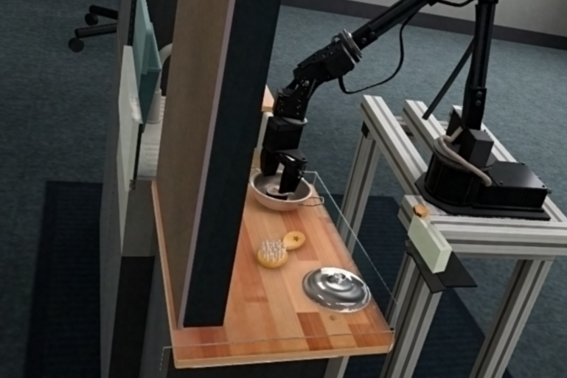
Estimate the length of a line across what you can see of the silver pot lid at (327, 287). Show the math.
Physical span ≈ 9.2 cm
Edge pixels: (302, 281), (370, 298)
Apparent span = √((370 - 302)² + (298 - 281)²) = 70 px
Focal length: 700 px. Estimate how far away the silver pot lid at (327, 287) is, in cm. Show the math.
Distance = focal length × physical span / apparent span = 700 × 9.2 / 70 = 92.0 cm
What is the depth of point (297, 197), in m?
1.087
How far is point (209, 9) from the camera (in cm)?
69.9
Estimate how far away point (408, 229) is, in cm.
107.7
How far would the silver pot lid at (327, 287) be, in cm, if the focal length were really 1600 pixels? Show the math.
Distance = focal length × physical span / apparent span = 1600 × 9.2 / 70 = 210.3 cm
